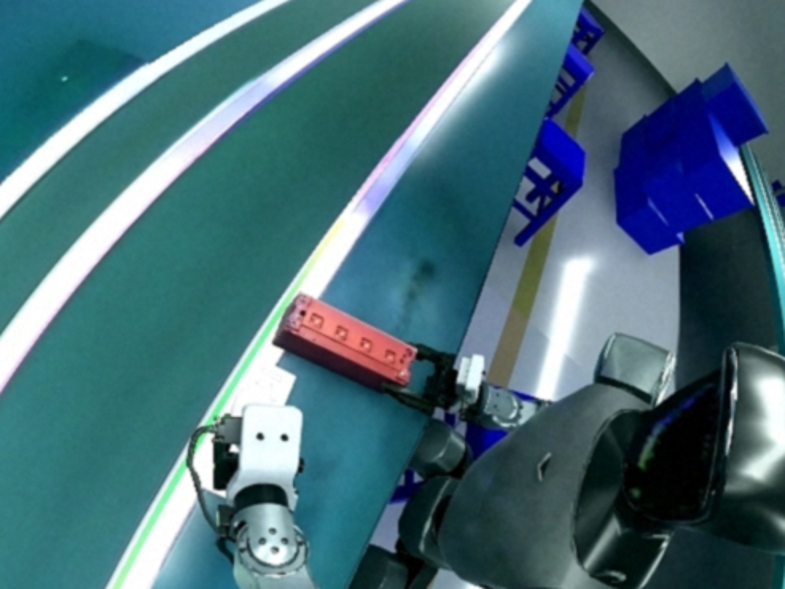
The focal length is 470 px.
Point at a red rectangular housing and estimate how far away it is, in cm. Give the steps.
Pixel: (324, 335)
Opposite edges: (282, 315), (410, 379)
Apparent size = √((410 - 282)² + (379 - 315)²) = 143 px
Real size ≈ 18.6 cm
Distance from the camera = focal length × real size / apparent size = 470 × 18.6 / 143 = 61.1 cm
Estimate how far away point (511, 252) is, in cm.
202.3
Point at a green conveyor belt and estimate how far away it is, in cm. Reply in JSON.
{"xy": [198, 311], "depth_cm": 57.5}
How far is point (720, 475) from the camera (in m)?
0.181
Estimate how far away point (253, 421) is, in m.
0.360
